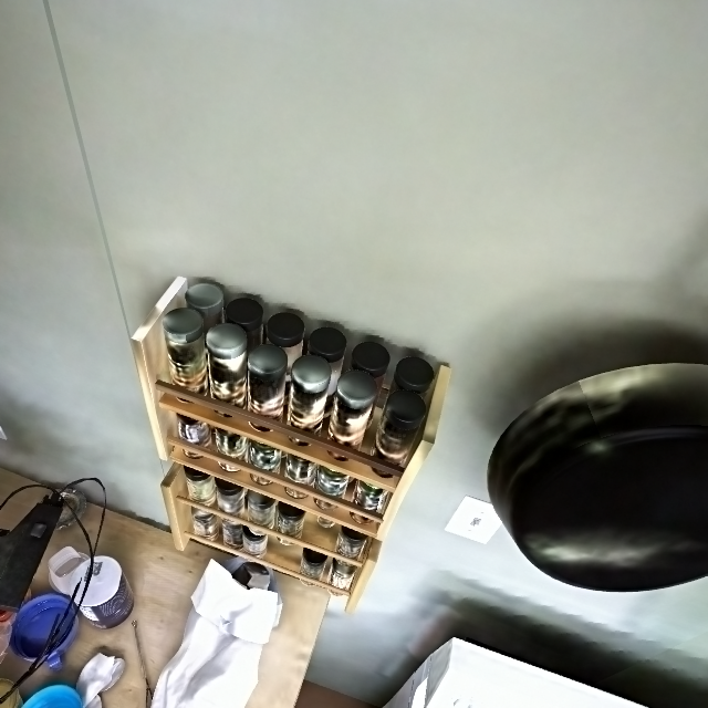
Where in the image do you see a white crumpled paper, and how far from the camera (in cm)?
[87,689], 91.7 cm

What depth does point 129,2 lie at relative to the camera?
1.387ft

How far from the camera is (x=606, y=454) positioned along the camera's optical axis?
16.13 inches

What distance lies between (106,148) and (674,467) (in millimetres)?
572

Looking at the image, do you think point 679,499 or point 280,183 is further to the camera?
point 280,183

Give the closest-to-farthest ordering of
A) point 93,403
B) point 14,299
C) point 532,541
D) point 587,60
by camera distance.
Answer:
point 587,60
point 532,541
point 14,299
point 93,403

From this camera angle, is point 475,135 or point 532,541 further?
point 532,541

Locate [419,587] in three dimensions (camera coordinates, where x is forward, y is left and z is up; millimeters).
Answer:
(1032, -125, -446)

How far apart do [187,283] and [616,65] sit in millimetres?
466

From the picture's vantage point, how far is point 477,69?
38.8 centimetres

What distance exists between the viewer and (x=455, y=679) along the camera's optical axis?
0.827 m

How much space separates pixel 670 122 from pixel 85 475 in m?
1.129

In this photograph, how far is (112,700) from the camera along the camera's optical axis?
93.8 centimetres

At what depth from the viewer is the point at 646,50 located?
1.157 ft

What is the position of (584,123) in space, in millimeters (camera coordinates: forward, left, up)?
(393, -167, 167)

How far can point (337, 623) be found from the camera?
4.279ft

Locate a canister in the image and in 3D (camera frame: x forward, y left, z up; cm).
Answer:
[111, 614], at (96.2, 43.1, -46.3)

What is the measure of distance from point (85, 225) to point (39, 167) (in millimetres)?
71

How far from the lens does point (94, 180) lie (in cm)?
55.7

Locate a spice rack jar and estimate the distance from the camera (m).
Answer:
(403, 430), 0.536 m
